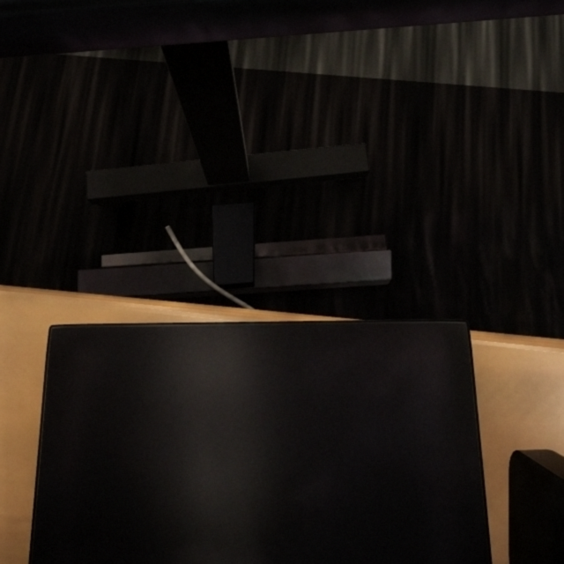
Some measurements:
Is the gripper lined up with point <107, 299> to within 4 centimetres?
no
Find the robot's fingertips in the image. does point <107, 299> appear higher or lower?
higher
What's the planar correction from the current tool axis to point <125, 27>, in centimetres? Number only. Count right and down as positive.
(-4.7, -12.3)
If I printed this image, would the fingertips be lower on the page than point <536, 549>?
no
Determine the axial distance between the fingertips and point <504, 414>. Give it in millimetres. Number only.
44
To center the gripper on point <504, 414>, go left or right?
right
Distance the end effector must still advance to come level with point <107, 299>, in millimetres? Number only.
53
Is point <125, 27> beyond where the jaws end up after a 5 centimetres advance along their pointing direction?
yes
